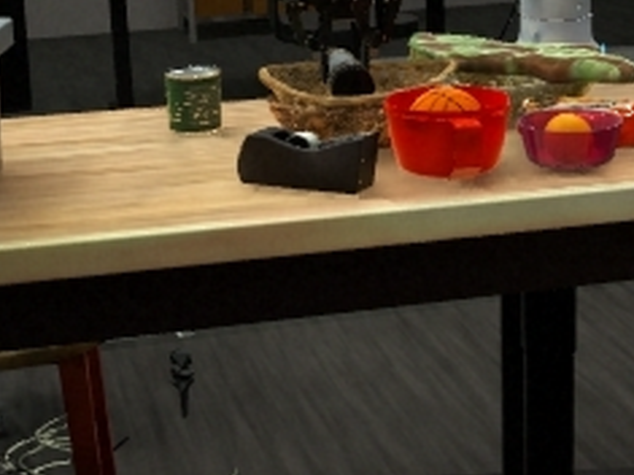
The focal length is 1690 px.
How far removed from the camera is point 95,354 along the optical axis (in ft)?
8.494

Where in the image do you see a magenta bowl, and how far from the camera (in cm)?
(562, 149), 184.2 cm

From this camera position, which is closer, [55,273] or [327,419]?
[55,273]

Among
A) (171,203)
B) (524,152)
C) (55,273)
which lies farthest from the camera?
(524,152)

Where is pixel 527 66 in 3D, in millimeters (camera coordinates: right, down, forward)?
(257, -209, 2051)

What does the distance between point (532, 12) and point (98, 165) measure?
87.6 centimetres

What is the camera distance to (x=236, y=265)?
1731 mm

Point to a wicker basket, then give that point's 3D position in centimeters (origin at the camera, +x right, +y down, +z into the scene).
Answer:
(446, 68), at (15.2, -19.8, 197.5)

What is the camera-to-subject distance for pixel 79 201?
1.813 m

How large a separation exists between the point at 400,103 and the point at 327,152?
15.9 cm

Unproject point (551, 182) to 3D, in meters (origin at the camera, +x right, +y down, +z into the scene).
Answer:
(0.254, -0.060, 1.816)

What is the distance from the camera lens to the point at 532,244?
1798mm

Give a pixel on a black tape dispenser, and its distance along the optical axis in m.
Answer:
[360,152], 1.774 m

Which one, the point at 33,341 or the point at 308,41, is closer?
the point at 33,341

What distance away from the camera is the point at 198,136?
208.0 centimetres

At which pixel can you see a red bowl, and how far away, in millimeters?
[476, 149], 1788 millimeters

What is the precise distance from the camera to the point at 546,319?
2.789 metres

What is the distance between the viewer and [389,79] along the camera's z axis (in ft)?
6.788

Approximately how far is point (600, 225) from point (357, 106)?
1.035 ft

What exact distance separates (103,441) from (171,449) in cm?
106.8

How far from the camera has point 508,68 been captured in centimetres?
206.5
